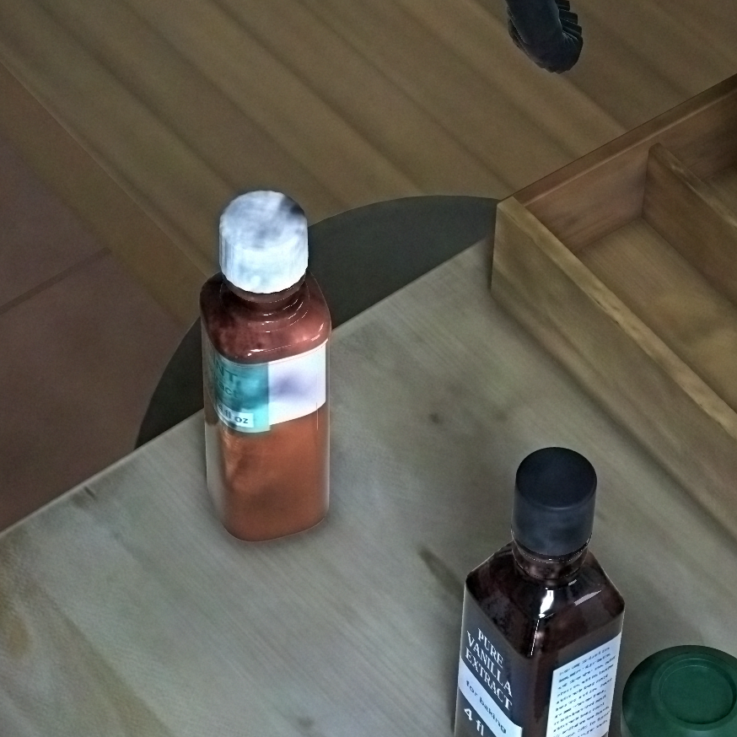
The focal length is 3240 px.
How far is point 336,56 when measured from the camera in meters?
2.589

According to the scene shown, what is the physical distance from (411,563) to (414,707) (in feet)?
0.196

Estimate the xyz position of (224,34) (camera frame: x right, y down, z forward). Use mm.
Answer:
(-116, -268, 2604)

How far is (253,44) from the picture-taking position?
2597mm

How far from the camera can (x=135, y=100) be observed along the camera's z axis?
8.382 ft

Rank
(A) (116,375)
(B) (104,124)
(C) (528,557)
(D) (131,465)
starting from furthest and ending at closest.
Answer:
(B) (104,124), (A) (116,375), (D) (131,465), (C) (528,557)

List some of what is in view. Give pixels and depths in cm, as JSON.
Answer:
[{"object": "dark bottle", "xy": [562, 629], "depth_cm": 99.2}, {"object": "small bottle", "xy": [286, 462], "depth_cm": 109.8}]

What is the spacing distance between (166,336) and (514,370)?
48.54 inches

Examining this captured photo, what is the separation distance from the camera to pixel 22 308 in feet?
7.922

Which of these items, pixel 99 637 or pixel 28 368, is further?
pixel 28 368

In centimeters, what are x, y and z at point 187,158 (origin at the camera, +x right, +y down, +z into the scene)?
(-14.0, -16.3, 251.6)

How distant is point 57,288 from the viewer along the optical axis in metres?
2.427

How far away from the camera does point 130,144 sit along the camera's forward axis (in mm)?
2524

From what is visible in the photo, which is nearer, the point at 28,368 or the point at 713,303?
the point at 713,303

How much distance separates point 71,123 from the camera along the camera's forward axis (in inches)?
99.91

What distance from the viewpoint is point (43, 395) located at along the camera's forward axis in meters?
2.361

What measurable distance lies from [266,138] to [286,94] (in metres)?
0.051

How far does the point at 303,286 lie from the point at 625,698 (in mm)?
188
